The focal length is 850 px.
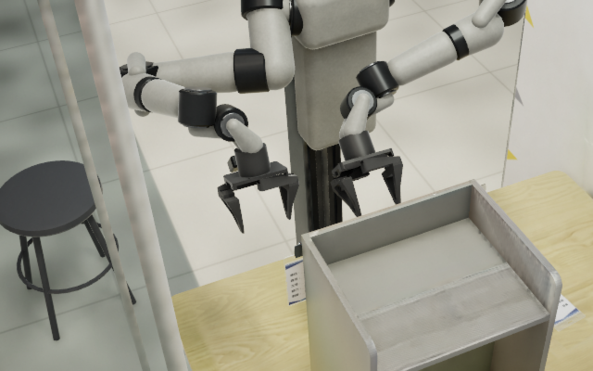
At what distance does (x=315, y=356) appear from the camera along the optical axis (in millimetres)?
1550

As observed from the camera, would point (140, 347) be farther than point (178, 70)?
Yes

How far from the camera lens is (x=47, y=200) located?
8.312 ft

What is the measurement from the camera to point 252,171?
145.5 centimetres

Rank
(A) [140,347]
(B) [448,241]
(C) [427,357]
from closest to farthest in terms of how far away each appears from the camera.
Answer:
1. (C) [427,357]
2. (B) [448,241]
3. (A) [140,347]

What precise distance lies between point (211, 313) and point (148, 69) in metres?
0.538

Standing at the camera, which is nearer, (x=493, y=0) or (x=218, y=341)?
(x=493, y=0)

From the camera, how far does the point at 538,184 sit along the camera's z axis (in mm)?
2061

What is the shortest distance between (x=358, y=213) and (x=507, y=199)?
66.7 centimetres

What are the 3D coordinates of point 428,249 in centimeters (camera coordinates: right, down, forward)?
(22.6, 11.0, 145.3)

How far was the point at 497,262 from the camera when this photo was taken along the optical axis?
4.663ft

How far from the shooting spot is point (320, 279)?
1.354 meters

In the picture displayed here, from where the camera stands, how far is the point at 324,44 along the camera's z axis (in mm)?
1696

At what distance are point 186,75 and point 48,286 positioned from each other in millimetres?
1238

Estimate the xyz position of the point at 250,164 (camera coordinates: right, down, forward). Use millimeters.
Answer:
(-78, -36, 1451)

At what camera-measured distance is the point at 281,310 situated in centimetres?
180.5

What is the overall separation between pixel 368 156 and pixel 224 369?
1.769 ft
